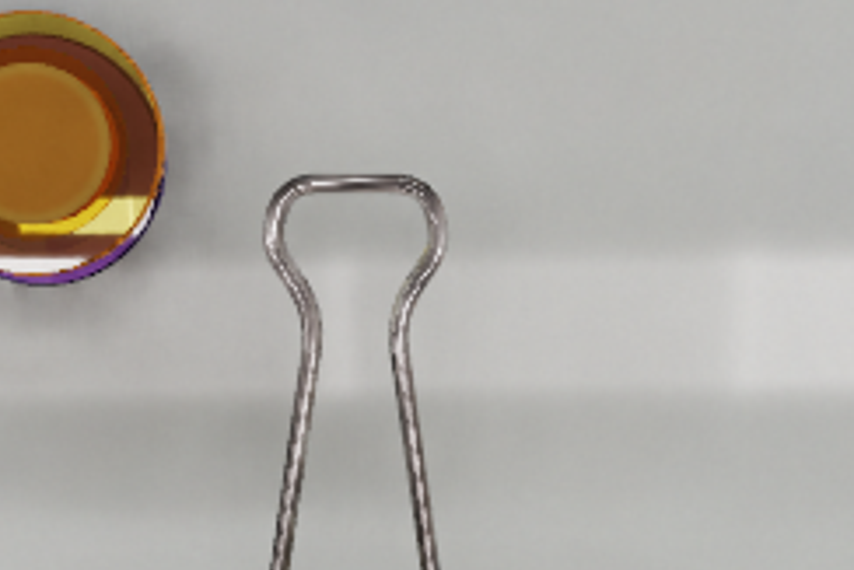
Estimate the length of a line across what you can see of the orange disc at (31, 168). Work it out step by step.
Real size ≈ 3.0 cm
Edges: (31, 10), (31, 275)
Size in pixels = 275 − 10 = 265 px
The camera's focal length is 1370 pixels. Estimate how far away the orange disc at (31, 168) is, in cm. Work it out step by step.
Depth = focal length × real size / size in pixels = 1370 × 3.0 / 265 = 15.5 cm
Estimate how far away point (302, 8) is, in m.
0.167
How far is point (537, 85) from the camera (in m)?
0.168
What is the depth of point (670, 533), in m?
0.178
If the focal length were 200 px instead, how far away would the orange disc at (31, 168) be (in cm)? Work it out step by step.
Depth = focal length × real size / size in pixels = 200 × 3.0 / 265 = 2.3 cm
